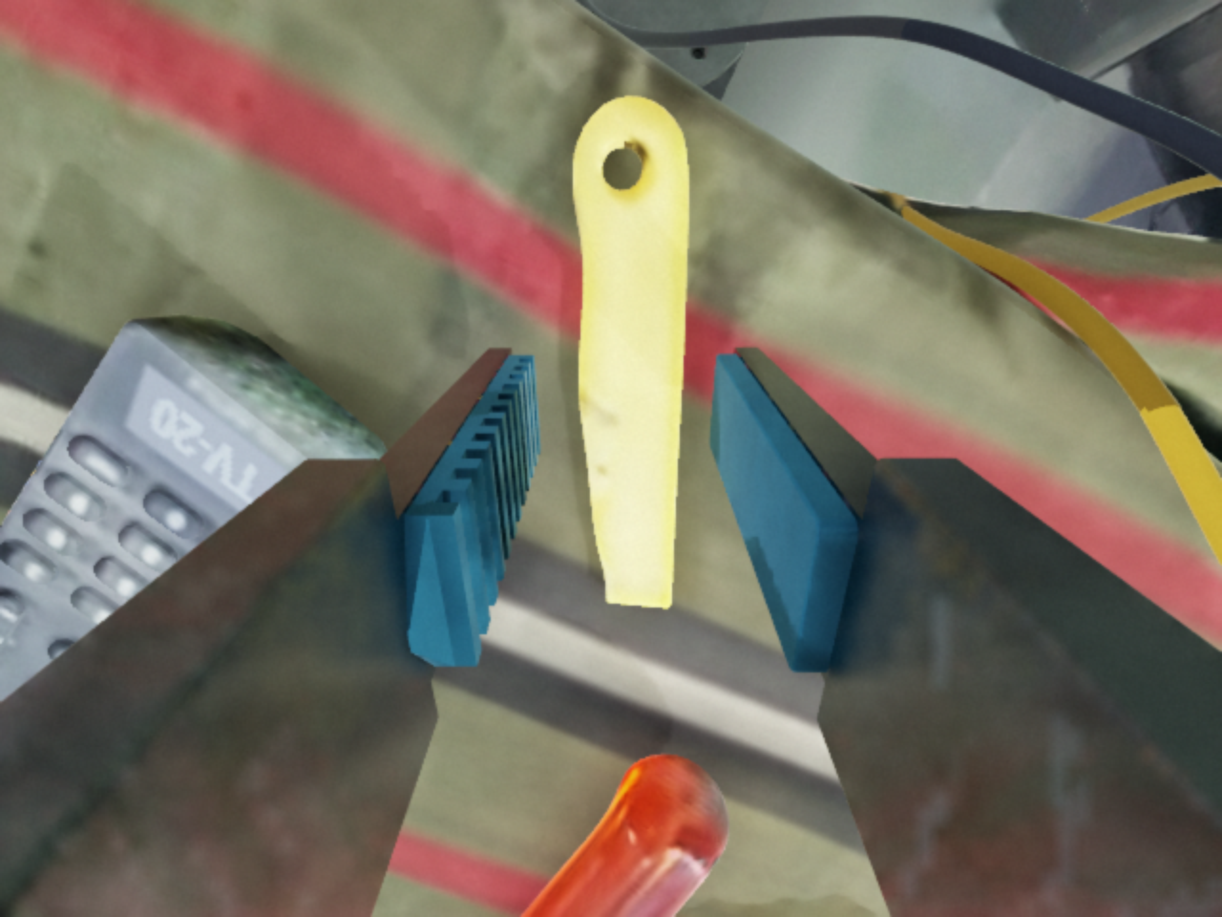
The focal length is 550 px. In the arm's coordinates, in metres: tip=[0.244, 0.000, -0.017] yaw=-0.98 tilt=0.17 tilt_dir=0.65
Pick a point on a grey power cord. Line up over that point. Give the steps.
Grey power cord: pixel (1198, 149)
Where the gripper would land: (622, 392)
Gap right in the picture ≈ 0.144 m
Gap up in the picture ≈ 0.050 m
Picture right, in the arm's axes = (cos(yaw), sin(yaw)) = (cos(-0.98), sin(-0.98)) = (0.557, -0.830)
Picture up, in the arm's axes = (-sin(yaw), cos(yaw)) = (0.830, 0.557)
Move = gap right * picture right + gap up * picture up = 0.144 * (0.557, -0.830) + 0.050 * (0.830, 0.557) = (0.122, -0.092) m
New position = tip + move = (0.244, 0.000) + (0.122, -0.092) = (0.366, -0.092) m
Length of the move = sqrt(0.122^2 + (-0.092)^2) = 0.153 m
Already lined up (within 0.02 m)? 0.153 >= 0.02, so no
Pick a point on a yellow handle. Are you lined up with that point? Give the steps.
Yellow handle: pixel (640, 409)
Where the gripper would land: (622, 392)
Gap right in the picture ≈ 0.003 m
Gap up in the picture ≈ -0.003 m
Picture right, in the arm's axes = (cos(yaw), sin(yaw)) = (cos(-0.98), sin(-0.98)) = (0.557, -0.830)
Picture up, in the arm's axes = (-sin(yaw), cos(yaw)) = (0.830, 0.557)
Move = gap right * picture right + gap up * picture up = 0.003 * (0.557, -0.830) + (-0.003) * (0.830, 0.557) = (-0.001, -0.004) m
New position = tip + move = (0.244, 0.000) + (-0.001, -0.004) = (0.243, -0.004) m
Length of the move = sqrt((-0.001)^2 + (-0.004)^2) = 0.004 m
Lined up (within 0.02 m)? 0.004 < 0.02, so yes
